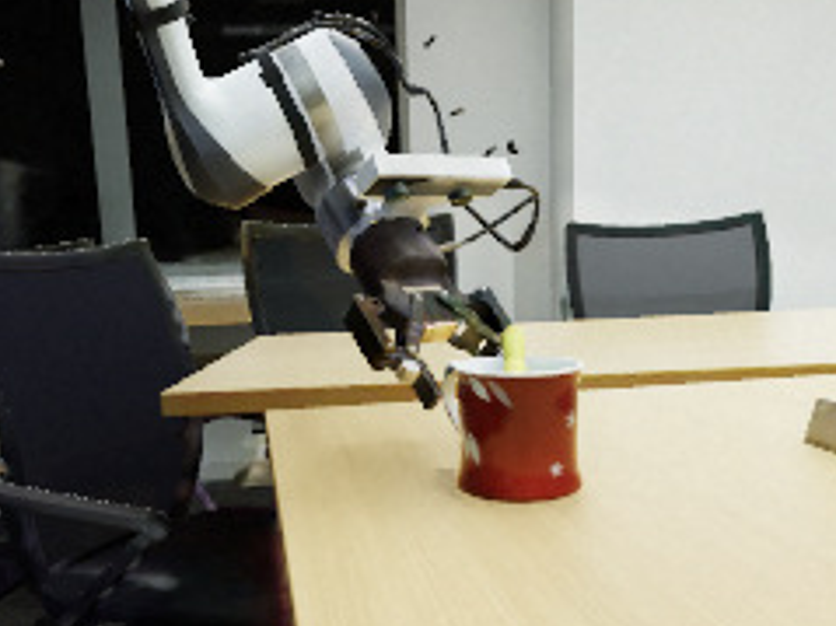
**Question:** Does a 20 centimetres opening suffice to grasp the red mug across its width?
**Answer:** Yes.

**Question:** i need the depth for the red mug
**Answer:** About 60.6 centimetres.

